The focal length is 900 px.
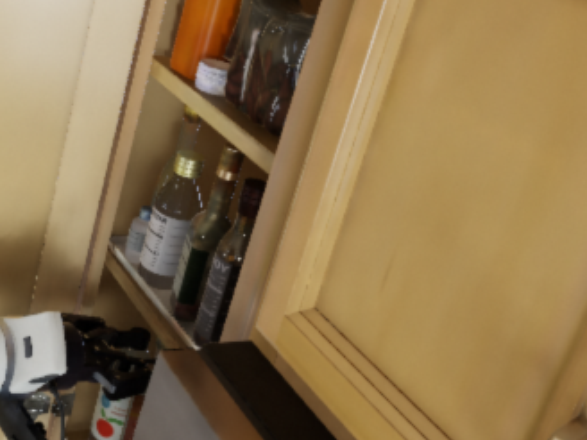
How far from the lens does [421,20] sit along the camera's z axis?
630 millimetres

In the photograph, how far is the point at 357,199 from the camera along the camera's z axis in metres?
0.686

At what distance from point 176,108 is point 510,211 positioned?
2.010 ft

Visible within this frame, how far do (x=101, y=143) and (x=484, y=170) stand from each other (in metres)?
0.572

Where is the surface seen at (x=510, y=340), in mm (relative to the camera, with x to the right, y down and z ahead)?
(132, 73, 574)

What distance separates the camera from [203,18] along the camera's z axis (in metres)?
0.964

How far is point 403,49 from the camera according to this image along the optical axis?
2.114 ft

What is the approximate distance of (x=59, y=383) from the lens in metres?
0.957

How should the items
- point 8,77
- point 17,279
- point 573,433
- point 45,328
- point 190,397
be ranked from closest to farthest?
point 573,433, point 190,397, point 45,328, point 8,77, point 17,279

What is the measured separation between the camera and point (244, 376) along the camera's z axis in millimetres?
763

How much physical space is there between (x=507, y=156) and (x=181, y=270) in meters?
0.514

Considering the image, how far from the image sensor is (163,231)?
3.403ft

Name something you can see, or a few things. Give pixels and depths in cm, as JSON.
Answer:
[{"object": "shelf", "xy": [161, 304], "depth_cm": 102.0}, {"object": "cupboard door", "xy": [426, 249], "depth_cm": 62.9}]

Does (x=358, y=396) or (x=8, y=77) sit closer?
(x=358, y=396)

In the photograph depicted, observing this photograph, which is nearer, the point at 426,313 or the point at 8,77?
the point at 426,313

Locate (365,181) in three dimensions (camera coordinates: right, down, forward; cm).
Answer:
(5.3, -2.9, 67.8)

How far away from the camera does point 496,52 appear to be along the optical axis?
1.898 ft

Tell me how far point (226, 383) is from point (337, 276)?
0.136 meters
